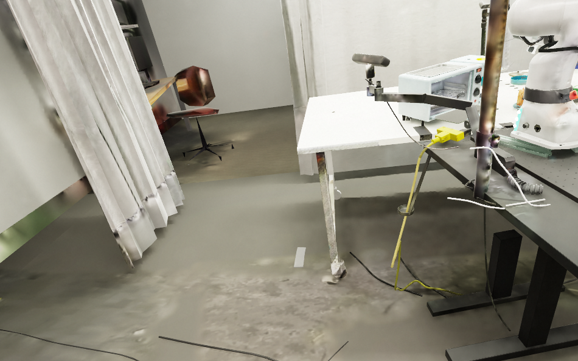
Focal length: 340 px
<question>what depth is the metal tray at [447, 68] at</question>
<answer>1.50 m</answer>
<question>Estimate how far from the lens the spot at [301, 8] is.</question>
<answer>2.30 m</answer>
<question>Could you tell me how far apart the spot at [451, 11] and the metal tray at [447, 68] really are?</question>
<answer>0.98 m</answer>
<question>Using depth, how far is the spot at [376, 22] from the spot at [338, 275]?</question>
<answer>1.66 m</answer>
<question>what depth is the spot at [376, 22] at</question>
<answer>2.28 m</answer>
<question>Could you estimate how far the spot at [330, 338] is from the camera?</question>
<answer>1.46 m</answer>
